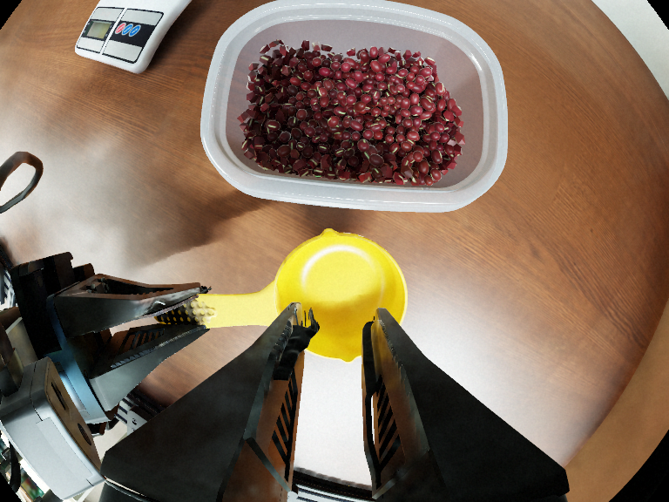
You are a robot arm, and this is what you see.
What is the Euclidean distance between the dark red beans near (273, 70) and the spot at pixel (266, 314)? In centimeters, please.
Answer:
approximately 14.2 cm
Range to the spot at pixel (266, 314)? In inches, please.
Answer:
approximately 5.2 in
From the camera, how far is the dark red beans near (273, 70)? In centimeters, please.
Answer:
approximately 14.0 cm
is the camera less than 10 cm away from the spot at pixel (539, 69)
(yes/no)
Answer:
no
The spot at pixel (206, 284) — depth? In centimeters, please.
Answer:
approximately 20.8 cm
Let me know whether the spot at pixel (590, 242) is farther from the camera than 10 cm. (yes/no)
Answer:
yes
